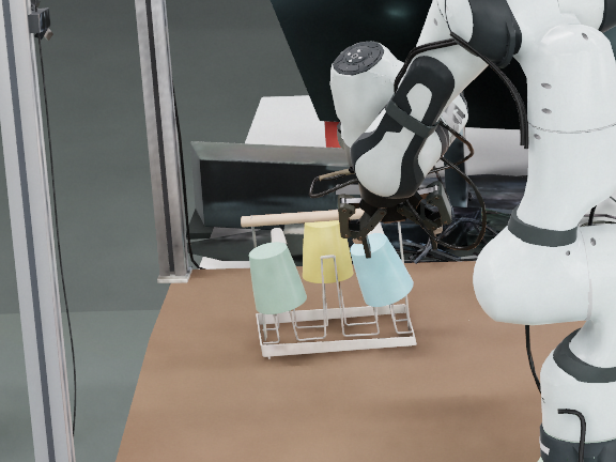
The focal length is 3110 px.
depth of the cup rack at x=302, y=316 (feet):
14.9
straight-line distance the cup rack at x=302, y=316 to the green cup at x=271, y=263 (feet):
0.7
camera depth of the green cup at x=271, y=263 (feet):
14.3
